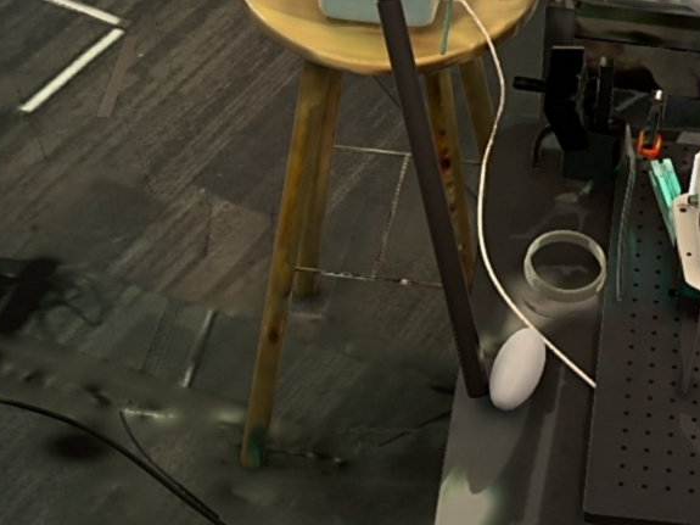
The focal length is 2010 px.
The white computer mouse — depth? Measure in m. 2.24
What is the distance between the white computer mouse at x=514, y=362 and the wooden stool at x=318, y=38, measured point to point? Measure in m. 0.65
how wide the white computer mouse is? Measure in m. 0.05
